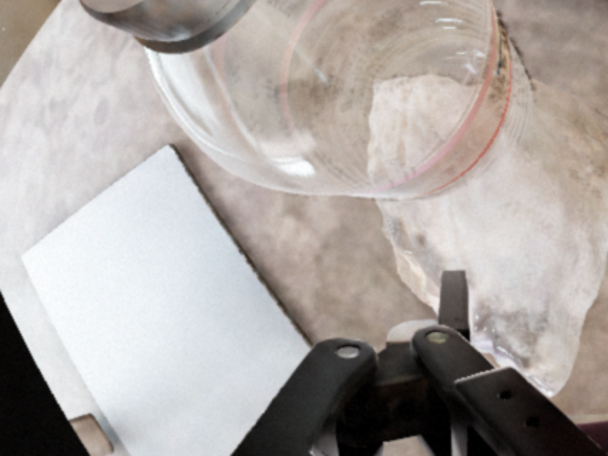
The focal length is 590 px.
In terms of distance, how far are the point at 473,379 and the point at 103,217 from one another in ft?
0.887

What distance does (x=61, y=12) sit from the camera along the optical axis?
352mm

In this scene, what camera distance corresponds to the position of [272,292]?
0.276 metres

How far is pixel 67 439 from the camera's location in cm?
20.3

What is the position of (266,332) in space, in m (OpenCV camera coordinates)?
(-0.019, 0.049, 0.276)

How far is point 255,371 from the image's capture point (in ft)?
0.919

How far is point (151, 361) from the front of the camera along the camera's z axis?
0.310m

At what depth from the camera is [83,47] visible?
340 mm

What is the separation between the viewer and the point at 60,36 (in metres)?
0.351

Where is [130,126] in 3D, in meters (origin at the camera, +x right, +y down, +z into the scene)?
(-0.100, -0.054, 0.319)

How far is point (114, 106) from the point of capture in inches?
12.81

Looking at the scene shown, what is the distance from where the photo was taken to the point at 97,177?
0.332 metres

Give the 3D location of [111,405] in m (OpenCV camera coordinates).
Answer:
(-0.117, 0.104, 0.327)
